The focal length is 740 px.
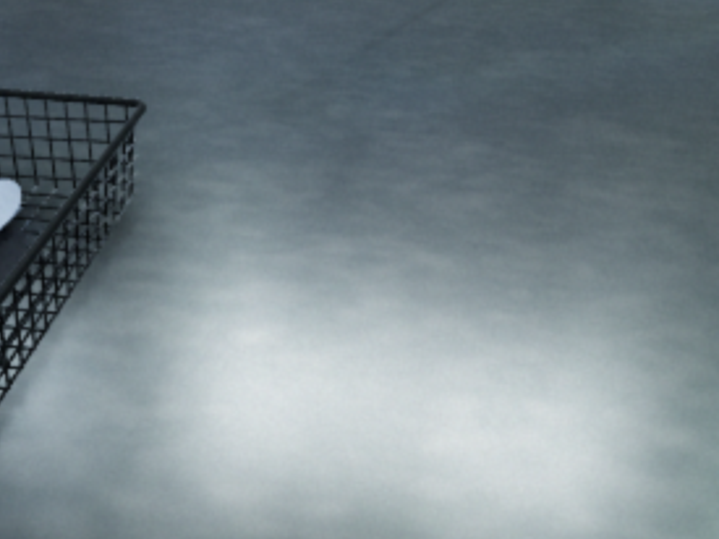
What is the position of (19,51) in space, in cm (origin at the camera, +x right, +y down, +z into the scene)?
(-22.5, -14.4, 47.9)

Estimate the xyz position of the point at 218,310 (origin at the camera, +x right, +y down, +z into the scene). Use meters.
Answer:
(-0.057, 0.016, 0.294)

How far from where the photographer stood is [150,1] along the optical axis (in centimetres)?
55.4

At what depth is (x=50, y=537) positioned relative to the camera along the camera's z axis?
0.712 feet

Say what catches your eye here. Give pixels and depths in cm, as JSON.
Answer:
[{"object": "black wire cutlery basket", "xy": [3, 268], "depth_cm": 30.2}, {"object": "white spoon", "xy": [1, 202], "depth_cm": 33.1}]

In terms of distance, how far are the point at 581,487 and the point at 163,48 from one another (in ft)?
1.27

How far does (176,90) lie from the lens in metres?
0.44

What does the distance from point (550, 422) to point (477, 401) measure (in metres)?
0.03

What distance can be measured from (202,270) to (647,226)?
20.2 centimetres

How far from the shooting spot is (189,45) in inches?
19.36

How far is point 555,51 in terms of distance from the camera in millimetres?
498

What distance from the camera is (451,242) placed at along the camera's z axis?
332 millimetres

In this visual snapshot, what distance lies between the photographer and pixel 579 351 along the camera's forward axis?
0.28 meters

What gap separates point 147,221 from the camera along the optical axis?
33.8 cm
